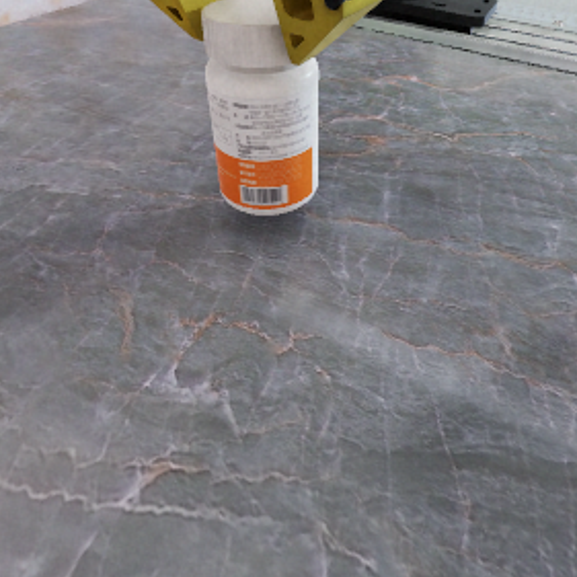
(1) Along the viewing direction, how far away is the spot at pixel 304,93, in inches? Number only.
Solution: 7
(2) What's the length of the vector from the white pill bottle cap seen at 249,21 to the spot at pixel 549,512, in inches? Number only.
Solution: 7
(3) Work out how far the spot at pixel 487,231 is from the camera's viewpoint. Answer in inches. Number only.
Solution: 8
(4) The white pill bottle cap seen at 249,21: more than 10 inches from the lens or not? Yes or no?
Solution: no
